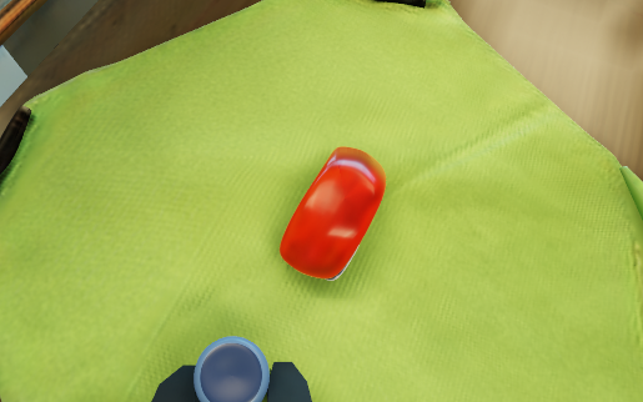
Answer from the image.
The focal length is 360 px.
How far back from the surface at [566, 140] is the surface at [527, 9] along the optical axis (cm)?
4.5 cm
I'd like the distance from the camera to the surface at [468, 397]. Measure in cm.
14.6 cm
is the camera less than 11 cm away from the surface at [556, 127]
Nope
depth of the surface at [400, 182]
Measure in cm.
18.3 cm
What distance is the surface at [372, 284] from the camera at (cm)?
16.0 cm
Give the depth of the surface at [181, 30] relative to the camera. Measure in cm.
21.0 cm
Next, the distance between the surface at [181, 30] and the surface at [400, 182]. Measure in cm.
15.3 cm
